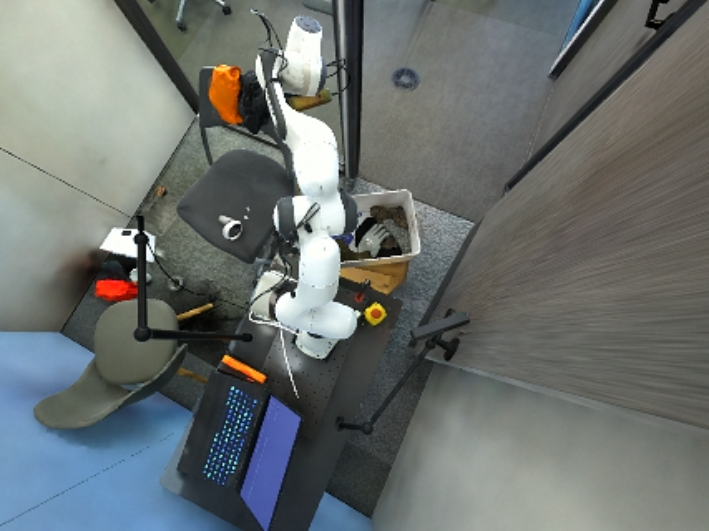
The white plastic storage bin at (366,201) has a depth from the camera of one hundred forty-three centimetres.
The distance from the camera to the red-orange crumpled cloth at (132,292) is two hundred three centimetres.
The white plastic storage bin at (366,201) lies at a distance from the laptop at (221,445) of about one hundred thirteen centimetres.
Measured point to point, the orange bar at (228,359) and the orange garment at (224,87) are one hundred four centimetres apart.
In camera coordinates, the surface at (268,399) has a depth of one hundred thirteen centimetres.
The depth of the laptop at (221,445) is one hundred ten centimetres.
The z-distance from the camera to the chair at (136,360) is one hundred fifty-five centimetres.
